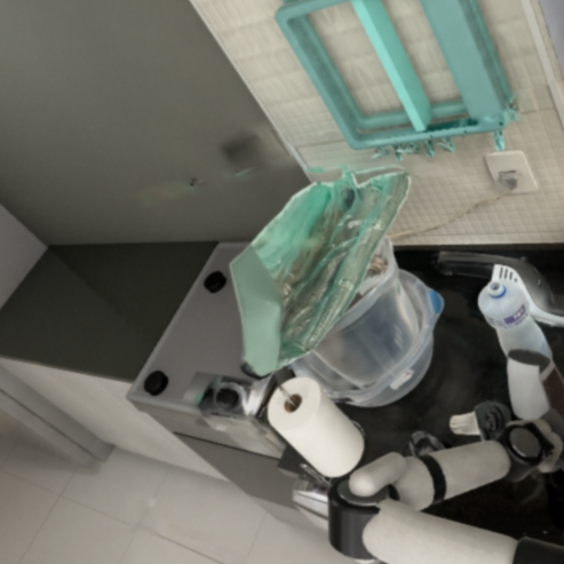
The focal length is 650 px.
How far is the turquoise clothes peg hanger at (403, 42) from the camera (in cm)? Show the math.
True size ≈ 33.6 cm
Edge pixels: (310, 78), (482, 13)
Apparent size = √((482 - 310)² + (78 - 13)²) = 184 px
Depth = focal length × true size / apparent size = 650 × 33.6 / 184 = 118.7 cm
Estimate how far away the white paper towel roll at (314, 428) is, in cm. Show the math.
True size ≈ 12.2 cm
Edge pixels: (295, 448), (337, 406)
Apparent size = √((337 - 295)² + (448 - 406)²) = 59 px
Depth = focal length × true size / apparent size = 650 × 12.2 / 59 = 134.4 cm
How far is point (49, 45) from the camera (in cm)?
183.9
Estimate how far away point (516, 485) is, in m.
1.212
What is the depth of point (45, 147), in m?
2.309
